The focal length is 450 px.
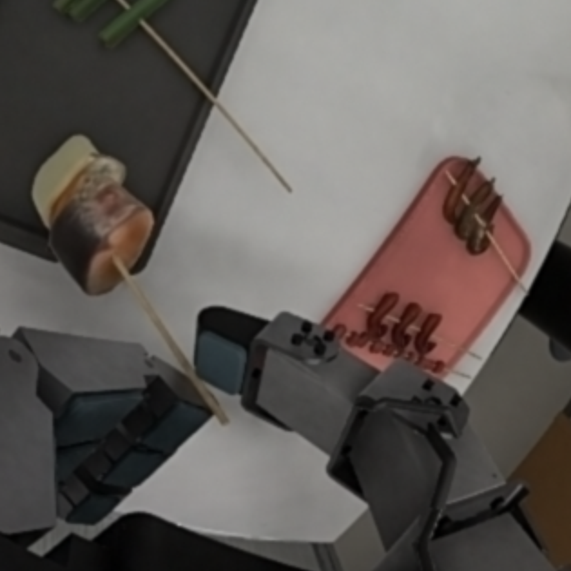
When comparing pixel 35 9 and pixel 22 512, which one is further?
pixel 35 9

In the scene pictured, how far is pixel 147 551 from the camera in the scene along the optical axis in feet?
0.217

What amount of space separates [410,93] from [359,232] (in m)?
0.147

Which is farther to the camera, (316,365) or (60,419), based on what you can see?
(316,365)

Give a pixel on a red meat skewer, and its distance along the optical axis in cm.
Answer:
[437,365], 53.9 cm

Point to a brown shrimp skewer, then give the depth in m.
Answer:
(475, 236), 0.471 m

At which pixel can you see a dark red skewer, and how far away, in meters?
(428, 323), 0.499 meters

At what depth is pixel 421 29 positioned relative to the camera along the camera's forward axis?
376mm

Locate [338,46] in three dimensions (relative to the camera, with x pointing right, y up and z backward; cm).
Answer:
(5.7, 20.9, -35.9)

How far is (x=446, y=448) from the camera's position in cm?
10.5

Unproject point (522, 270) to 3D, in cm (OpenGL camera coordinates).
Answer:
(31.3, 0.9, -53.1)

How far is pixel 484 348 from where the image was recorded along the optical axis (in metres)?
0.587

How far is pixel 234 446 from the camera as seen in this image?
52.2cm

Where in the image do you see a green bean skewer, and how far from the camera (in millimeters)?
(142, 11), 240 millimeters

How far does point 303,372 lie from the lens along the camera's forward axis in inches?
5.44

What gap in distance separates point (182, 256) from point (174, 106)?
5.93 inches

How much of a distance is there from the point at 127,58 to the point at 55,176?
100mm

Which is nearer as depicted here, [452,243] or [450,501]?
[450,501]

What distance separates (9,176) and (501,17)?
51.3 cm

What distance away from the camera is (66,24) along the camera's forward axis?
0.775ft

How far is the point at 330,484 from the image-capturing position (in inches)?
24.16
